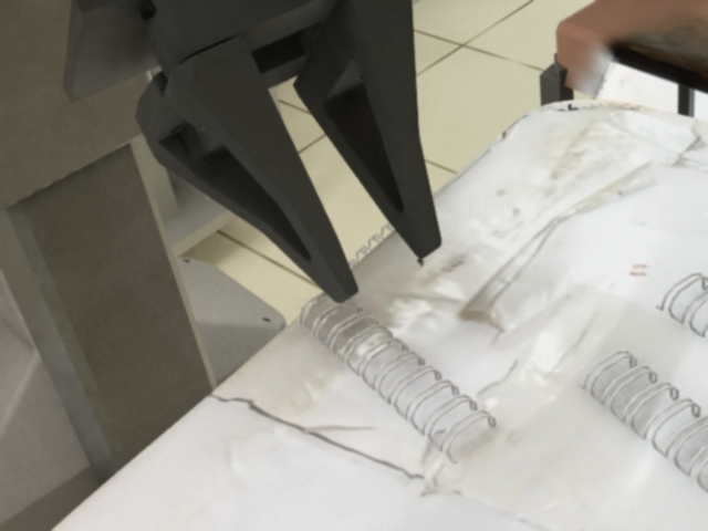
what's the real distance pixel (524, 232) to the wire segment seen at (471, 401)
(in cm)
8.8 centimeters
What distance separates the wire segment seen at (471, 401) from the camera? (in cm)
32.8 centimeters
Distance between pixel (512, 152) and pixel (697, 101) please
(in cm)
52.0 centimeters
